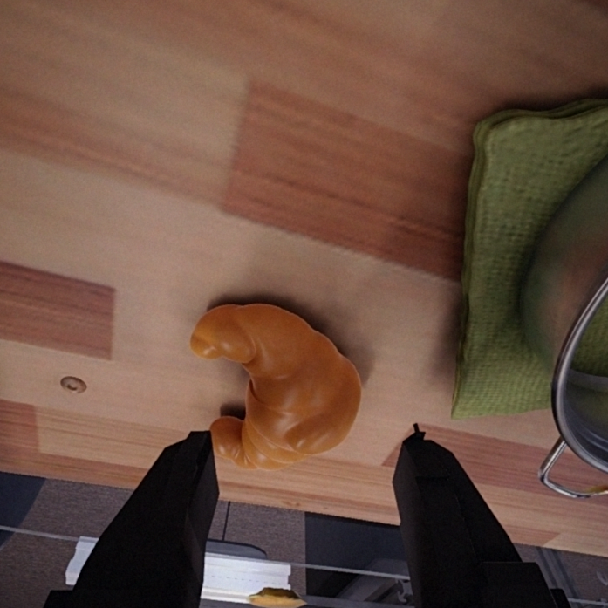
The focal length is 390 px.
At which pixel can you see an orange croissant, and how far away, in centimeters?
(290, 377), 10.5 centimeters

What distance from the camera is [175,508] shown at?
0.081 meters

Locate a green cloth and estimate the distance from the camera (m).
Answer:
(522,206), 0.084 m

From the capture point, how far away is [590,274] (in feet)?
0.237

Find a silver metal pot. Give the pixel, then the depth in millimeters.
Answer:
[604,436], 98 millimeters

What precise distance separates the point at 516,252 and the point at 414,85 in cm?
4.3

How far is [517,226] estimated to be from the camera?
8.7 cm

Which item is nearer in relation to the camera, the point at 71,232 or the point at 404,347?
the point at 71,232

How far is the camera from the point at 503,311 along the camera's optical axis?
0.101 metres

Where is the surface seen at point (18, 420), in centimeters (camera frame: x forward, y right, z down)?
(14.1, -10.3, 4.2)

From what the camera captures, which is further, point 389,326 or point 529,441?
point 529,441

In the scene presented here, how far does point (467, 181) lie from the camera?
0.092m

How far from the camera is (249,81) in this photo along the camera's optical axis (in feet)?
0.261

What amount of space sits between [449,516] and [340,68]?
91 millimetres

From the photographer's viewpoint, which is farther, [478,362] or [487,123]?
[478,362]

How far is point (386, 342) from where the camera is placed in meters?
0.121

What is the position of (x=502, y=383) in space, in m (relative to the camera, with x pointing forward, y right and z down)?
(0.117, 0.059, 0.024)

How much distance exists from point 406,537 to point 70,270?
10.9 centimetres

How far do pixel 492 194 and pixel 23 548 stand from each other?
191.1 cm

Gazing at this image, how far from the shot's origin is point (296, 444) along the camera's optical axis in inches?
4.29
